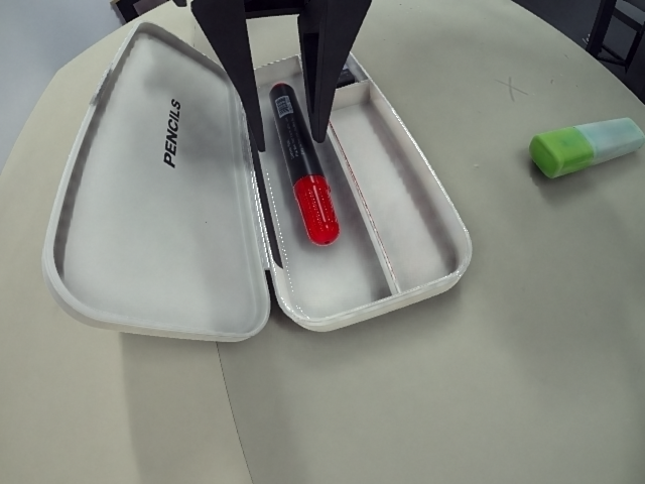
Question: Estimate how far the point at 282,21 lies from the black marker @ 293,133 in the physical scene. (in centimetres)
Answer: 22 cm

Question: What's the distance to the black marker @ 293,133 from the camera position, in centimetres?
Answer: 17 cm

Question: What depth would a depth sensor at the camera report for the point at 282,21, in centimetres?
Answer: 29 cm

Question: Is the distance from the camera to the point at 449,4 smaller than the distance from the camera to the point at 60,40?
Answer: yep

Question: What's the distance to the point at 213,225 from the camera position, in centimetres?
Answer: 13 cm

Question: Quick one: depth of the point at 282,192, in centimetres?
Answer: 18 cm

